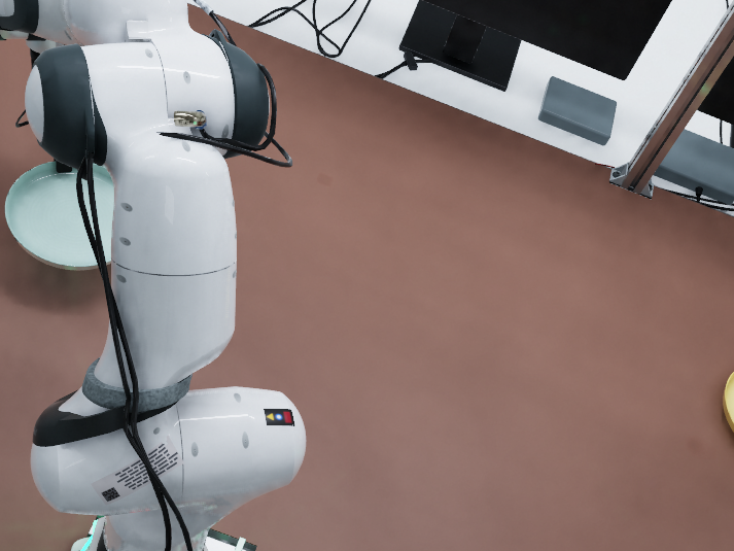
camera-to-surface at column 571, row 55 distance: 1.9 metres
deeper of the surface at column 21, row 507 and the surface at column 496, row 366: the surface at column 496, row 366
larger camera distance the surface at column 591, row 437 or the surface at column 489, row 128: the surface at column 489, row 128
